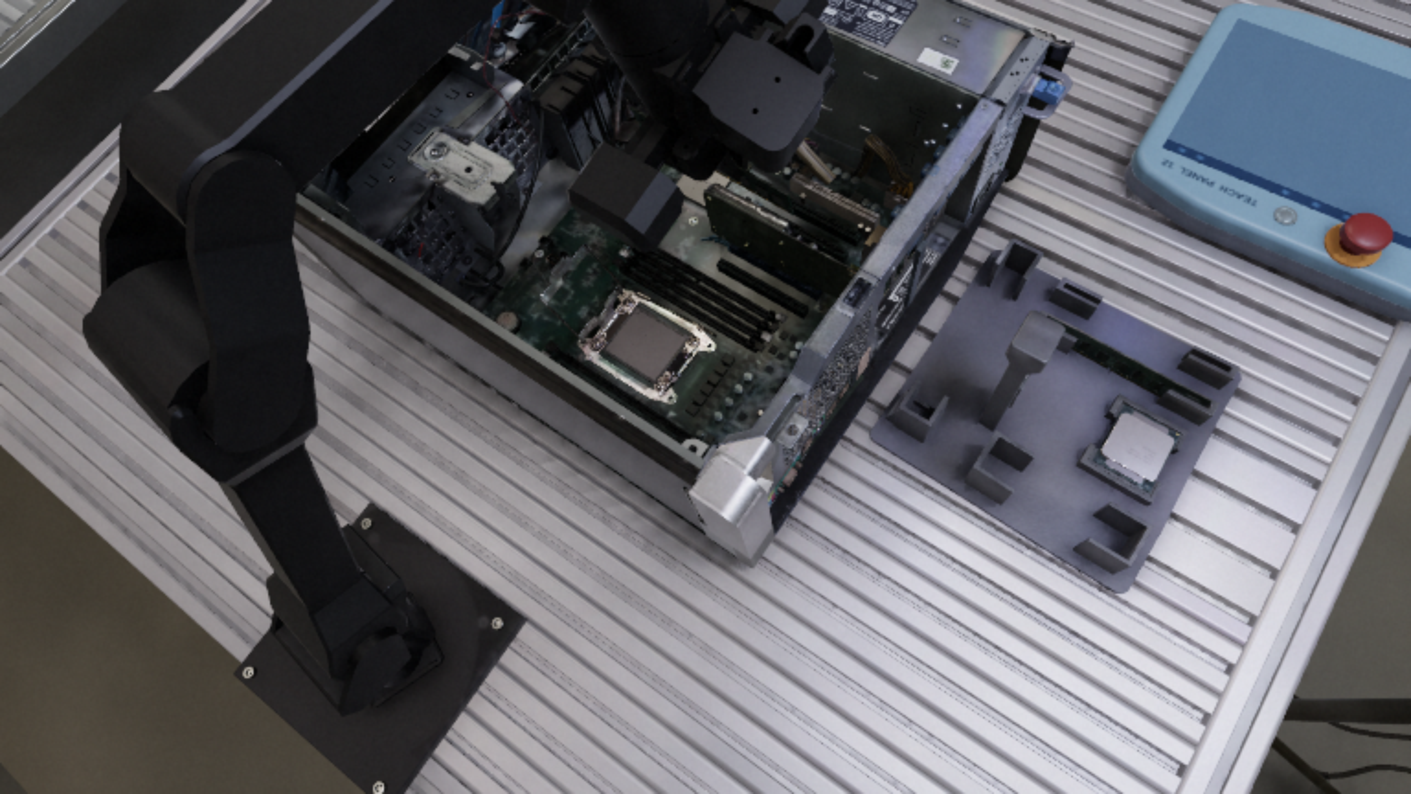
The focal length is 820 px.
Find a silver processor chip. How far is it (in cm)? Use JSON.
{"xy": [1141, 449], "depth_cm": 62.5}
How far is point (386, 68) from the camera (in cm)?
29.7
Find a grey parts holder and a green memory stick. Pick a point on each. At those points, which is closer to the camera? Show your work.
Grey parts holder: at (1020, 366), depth: about 55.4 cm
Green memory stick: at (1123, 370), depth: about 65.0 cm
Depths: 55.4 < 65.0
Closer to the camera: grey parts holder
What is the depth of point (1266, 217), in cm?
66.1
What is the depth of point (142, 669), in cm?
135.2
